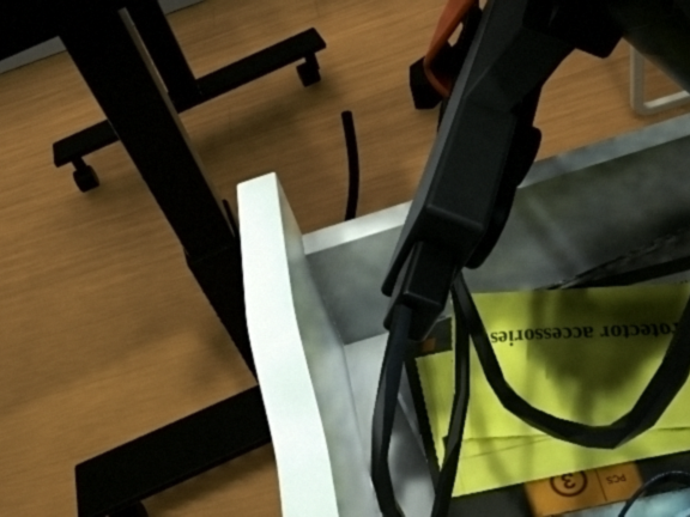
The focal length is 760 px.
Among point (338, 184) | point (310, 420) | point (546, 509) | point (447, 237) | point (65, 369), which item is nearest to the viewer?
point (447, 237)

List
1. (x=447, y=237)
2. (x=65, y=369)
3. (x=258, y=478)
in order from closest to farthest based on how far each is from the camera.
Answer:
(x=447, y=237), (x=258, y=478), (x=65, y=369)

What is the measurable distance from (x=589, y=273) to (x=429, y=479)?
0.355ft

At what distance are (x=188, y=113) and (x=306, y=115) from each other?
0.316m

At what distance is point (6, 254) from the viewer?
1548 mm

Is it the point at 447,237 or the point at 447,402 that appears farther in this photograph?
the point at 447,402

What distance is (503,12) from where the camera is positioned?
0.726 feet

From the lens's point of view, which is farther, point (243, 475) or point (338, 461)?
point (243, 475)

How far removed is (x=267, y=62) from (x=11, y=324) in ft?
2.407

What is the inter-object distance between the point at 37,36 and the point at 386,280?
0.466m

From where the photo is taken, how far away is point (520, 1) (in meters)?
0.215

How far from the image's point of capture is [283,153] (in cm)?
152.5

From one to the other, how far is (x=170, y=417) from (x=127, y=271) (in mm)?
374

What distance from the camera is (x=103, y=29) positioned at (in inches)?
22.65

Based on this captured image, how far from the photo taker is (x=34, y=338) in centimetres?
134.1

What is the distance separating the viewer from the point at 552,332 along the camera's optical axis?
292 mm

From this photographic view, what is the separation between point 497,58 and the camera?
204 mm

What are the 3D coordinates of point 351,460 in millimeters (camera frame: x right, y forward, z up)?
(2, 265, -70)

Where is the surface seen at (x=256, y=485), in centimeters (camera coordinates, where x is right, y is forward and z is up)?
(-11.8, 101.2, -30.4)

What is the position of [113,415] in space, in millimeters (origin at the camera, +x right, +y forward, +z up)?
(-360, 1164, -245)

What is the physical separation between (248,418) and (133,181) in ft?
2.667

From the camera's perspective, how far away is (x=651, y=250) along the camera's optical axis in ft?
1.048

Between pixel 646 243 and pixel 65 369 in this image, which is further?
pixel 65 369
